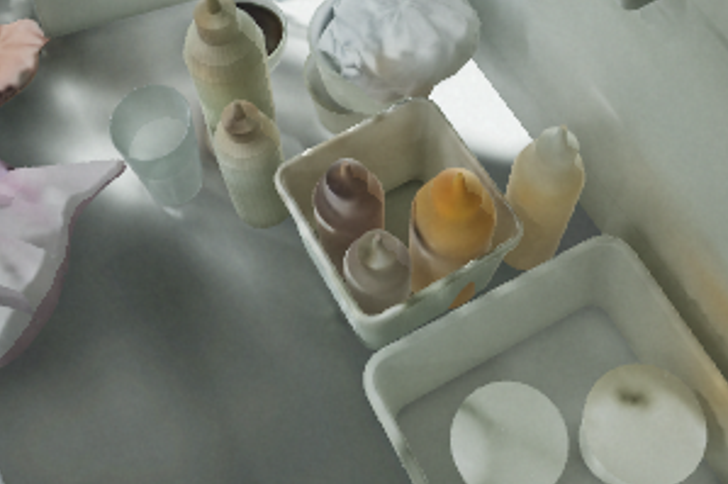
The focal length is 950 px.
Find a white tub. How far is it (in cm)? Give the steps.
Location: (648, 414)
Edge pixels: (580, 425), (706, 425)
Size in pixels = 706 - 580 = 126 px
Physical size ~ 10.9 cm
Depth = focal length * physical size / size in pixels = 950 * 10.9 / 126 = 82.2 cm
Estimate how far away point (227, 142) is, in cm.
85.9
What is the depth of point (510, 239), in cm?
84.0
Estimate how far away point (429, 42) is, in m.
0.839
